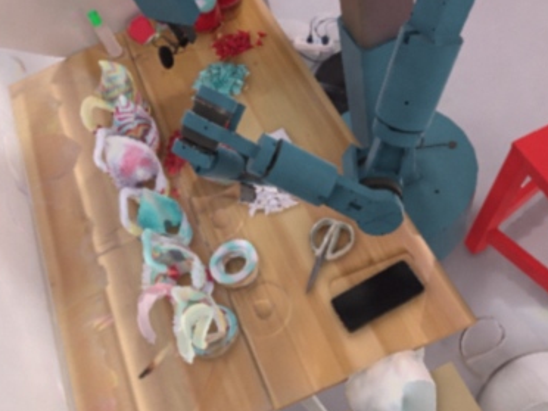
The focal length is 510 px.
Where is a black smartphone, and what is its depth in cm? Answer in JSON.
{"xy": [374, 301], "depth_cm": 95.7}
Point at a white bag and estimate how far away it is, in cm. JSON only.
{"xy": [410, 398], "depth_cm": 88.0}
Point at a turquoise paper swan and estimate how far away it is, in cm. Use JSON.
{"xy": [164, 211], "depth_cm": 111.7}
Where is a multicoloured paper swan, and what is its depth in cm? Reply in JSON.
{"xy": [125, 123], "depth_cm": 123.2}
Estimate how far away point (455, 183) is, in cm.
155.5
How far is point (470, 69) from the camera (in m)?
2.101
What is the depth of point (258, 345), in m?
0.978
